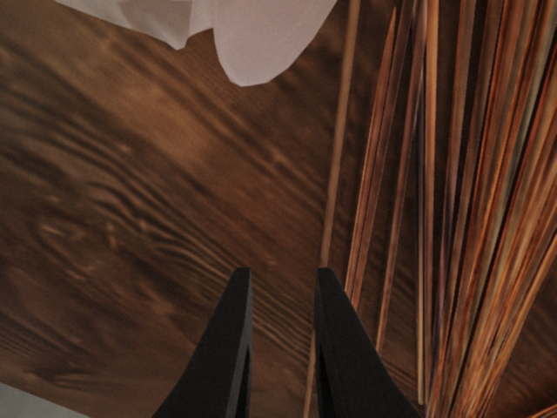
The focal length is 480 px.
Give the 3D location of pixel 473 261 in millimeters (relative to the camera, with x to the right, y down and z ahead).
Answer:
(65, 17, 160)

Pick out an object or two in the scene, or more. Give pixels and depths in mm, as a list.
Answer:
- brown skewer (346, 62): 119 mm
- bare skewer (406, 145): 134 mm

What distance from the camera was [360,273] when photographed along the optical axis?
172 mm

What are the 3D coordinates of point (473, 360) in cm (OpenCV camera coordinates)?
(8.0, 6.1, 19.7)

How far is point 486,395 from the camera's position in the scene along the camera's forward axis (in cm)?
21.8

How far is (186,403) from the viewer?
2.60 inches

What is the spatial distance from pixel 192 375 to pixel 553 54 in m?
0.108

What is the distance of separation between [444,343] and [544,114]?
11.0cm

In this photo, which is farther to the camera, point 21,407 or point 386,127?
point 21,407

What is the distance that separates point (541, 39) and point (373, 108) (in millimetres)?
41

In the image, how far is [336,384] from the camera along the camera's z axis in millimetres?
74

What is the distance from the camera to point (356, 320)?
0.083 metres

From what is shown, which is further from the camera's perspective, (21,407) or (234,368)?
(21,407)

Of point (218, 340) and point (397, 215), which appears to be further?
point (397, 215)

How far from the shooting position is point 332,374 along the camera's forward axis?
0.079 m

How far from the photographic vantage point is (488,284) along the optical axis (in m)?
0.174

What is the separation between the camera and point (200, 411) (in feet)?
0.213
